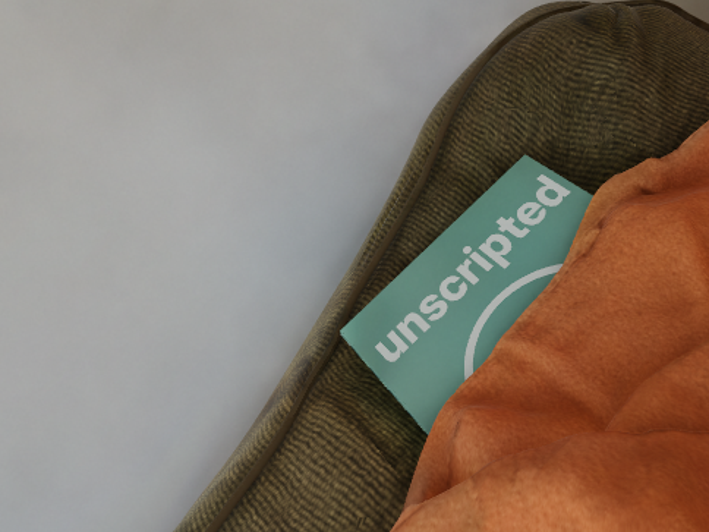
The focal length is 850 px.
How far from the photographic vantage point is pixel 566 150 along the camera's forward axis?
52.6 centimetres

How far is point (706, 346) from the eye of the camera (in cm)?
35.4

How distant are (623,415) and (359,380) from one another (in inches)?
7.71

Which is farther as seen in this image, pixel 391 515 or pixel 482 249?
pixel 482 249

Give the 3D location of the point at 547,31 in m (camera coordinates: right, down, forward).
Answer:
(0.123, -0.150, 0.538)

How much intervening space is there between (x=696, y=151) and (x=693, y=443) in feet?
0.702

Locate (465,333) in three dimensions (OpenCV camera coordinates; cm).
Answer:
(6.1, 3.7, 46.5)

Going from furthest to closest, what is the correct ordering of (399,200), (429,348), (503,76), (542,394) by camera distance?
(399,200)
(503,76)
(429,348)
(542,394)

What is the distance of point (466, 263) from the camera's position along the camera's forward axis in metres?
0.492

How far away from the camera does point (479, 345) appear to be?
0.456 m

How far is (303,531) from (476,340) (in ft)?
0.440

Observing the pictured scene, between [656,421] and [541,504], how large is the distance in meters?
0.065

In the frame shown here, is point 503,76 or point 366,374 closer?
point 366,374

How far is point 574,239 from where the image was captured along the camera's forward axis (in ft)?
1.497

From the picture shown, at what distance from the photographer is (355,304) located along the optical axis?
1.815 ft

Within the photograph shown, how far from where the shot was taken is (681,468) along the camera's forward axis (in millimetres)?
302

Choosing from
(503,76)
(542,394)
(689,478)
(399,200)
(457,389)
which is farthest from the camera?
(399,200)

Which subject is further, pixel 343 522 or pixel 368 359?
pixel 368 359

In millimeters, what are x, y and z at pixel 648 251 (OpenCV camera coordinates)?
(145, -7, 416)

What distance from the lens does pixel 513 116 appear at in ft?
1.767

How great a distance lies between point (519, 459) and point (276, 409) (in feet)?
0.788

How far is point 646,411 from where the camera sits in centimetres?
34.0

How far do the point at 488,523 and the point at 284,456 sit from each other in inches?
7.40
